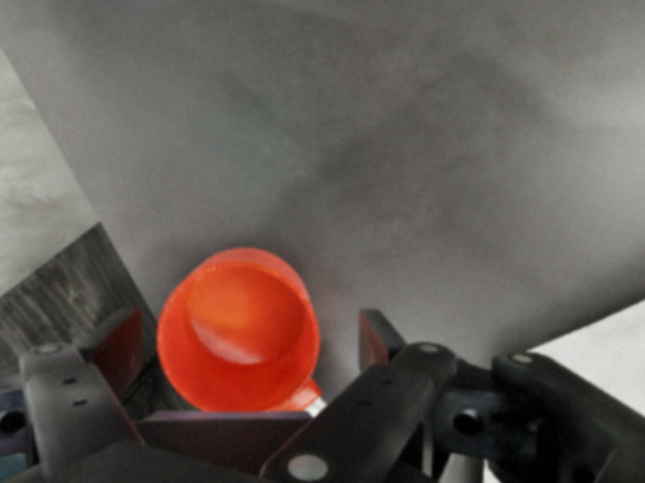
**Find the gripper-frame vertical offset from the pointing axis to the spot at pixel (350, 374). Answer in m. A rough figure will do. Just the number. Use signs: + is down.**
0.02

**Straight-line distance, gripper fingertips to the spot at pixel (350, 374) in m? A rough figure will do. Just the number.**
0.05

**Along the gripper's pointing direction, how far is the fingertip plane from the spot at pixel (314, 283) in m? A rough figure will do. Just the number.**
0.02

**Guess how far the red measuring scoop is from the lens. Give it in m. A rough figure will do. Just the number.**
0.17

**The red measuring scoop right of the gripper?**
No

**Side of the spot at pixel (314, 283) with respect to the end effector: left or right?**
right

